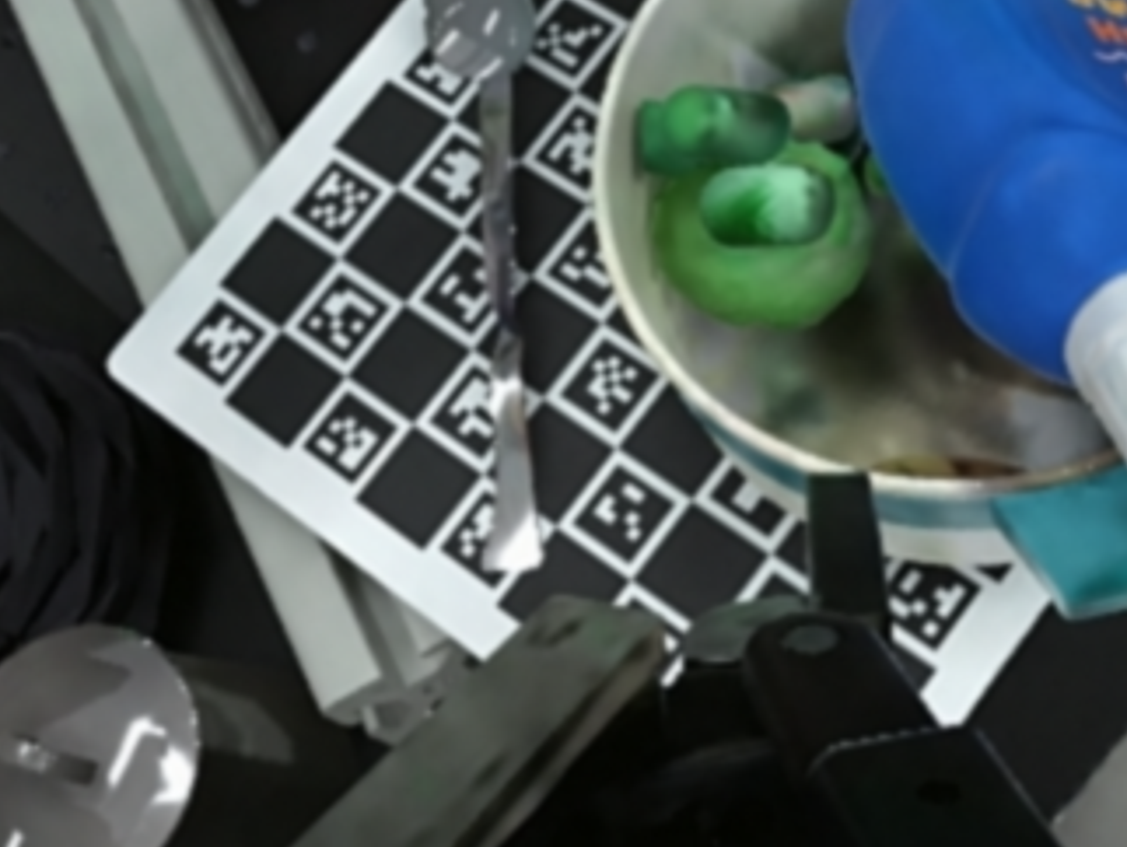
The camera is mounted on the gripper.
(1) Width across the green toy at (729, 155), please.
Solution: That'd be about 38 millimeters.
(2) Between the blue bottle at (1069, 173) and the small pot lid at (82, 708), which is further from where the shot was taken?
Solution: I'd go with the small pot lid.
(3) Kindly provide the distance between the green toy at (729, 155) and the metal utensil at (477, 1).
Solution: The distance is about 104 millimeters.
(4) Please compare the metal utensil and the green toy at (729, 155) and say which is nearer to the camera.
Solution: The green toy, it seems.
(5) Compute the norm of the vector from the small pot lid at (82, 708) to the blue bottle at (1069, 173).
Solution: They're about 214 millimeters apart.
